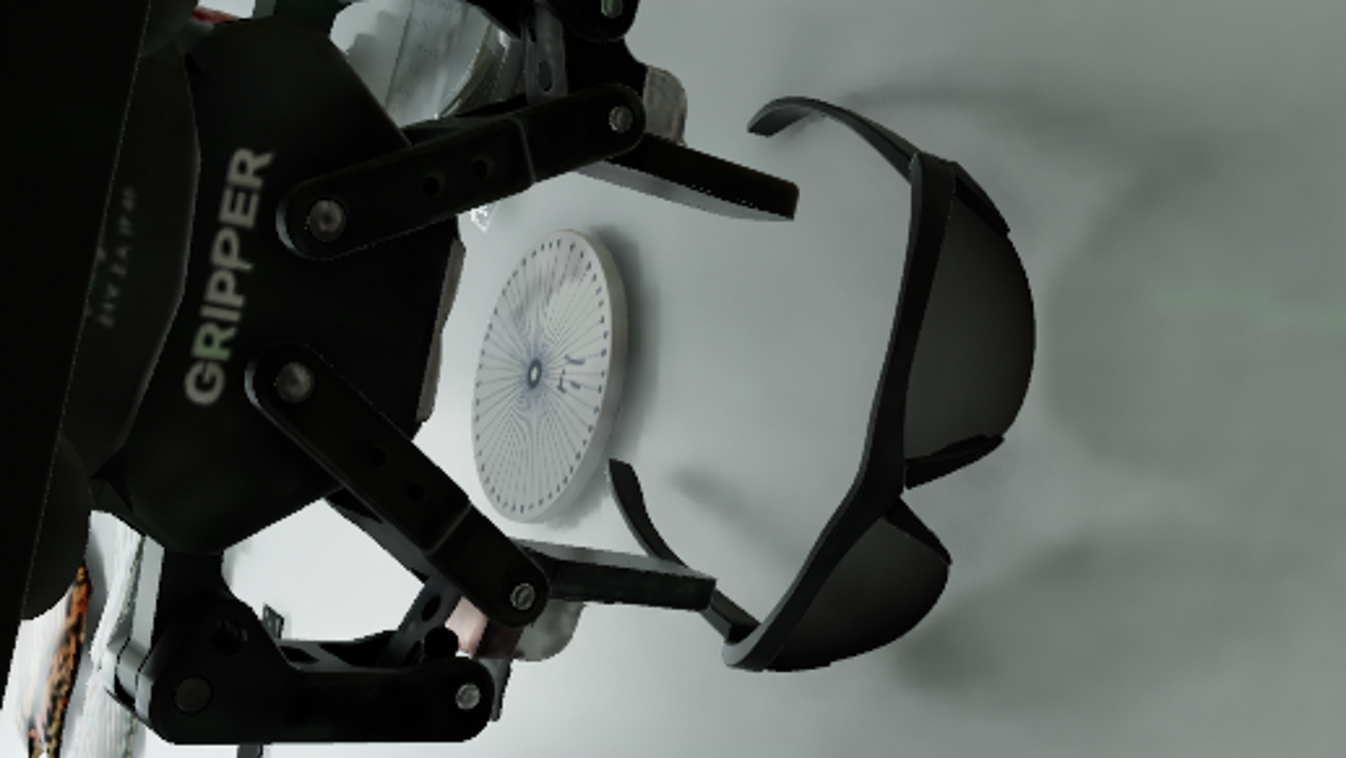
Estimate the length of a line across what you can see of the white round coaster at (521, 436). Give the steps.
Physical size ≈ 10.2 cm
Opposite edges: (520, 523), (579, 231)
Size in the image = √((579 − 520)² + (523 − 231)²) = 298 px
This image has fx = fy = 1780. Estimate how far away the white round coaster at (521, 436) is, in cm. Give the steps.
Depth = focal length × physical size / size in the image = 1780 × 10.2 / 298 = 60.9 cm
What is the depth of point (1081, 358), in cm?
40.4
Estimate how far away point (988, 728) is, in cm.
41.2
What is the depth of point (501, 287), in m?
0.68
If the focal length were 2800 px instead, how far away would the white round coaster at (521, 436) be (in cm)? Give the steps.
Depth = focal length × physical size / size in the image = 2800 × 10.2 / 298 = 95.8 cm
